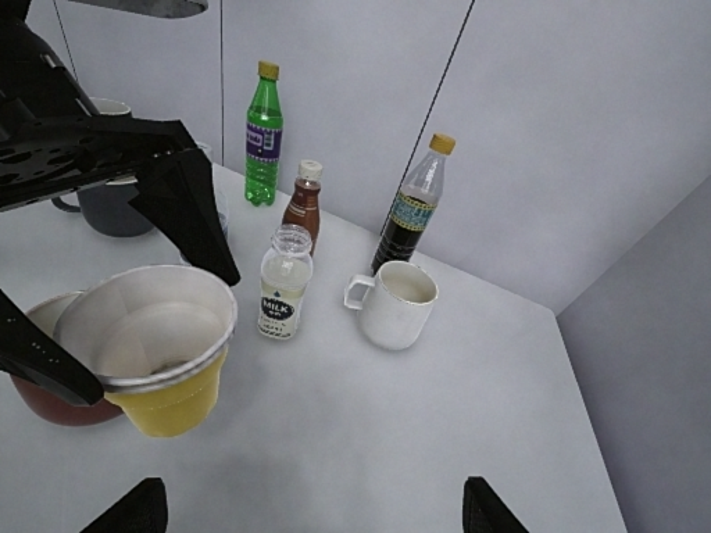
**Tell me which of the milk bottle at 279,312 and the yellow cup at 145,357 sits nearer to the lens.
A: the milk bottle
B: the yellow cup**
B: the yellow cup

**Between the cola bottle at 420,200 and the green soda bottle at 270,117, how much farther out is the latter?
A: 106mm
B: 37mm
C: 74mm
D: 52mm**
C: 74mm

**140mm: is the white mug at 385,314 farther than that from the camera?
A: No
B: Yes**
B: Yes

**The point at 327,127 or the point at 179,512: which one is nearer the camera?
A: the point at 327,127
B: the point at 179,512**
B: the point at 179,512

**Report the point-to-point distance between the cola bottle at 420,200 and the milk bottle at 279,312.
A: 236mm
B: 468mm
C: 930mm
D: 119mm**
A: 236mm

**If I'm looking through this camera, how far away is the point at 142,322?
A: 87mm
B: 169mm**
B: 169mm

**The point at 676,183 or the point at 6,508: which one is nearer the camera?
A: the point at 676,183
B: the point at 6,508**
B: the point at 6,508

